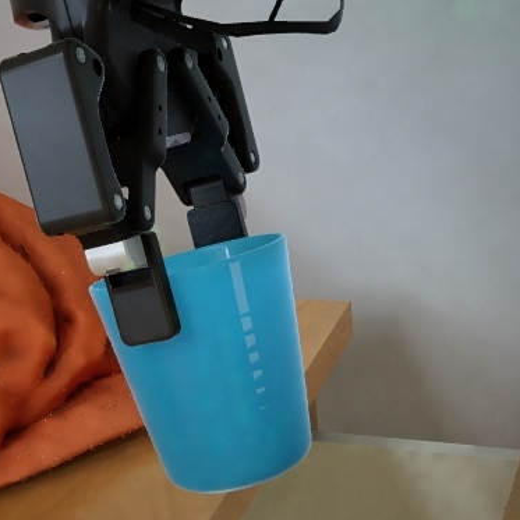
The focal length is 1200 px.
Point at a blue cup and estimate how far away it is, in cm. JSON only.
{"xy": [241, 347], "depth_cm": 42.5}
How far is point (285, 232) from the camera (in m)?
0.785
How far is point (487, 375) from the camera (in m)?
0.775
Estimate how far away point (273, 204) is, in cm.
77.8
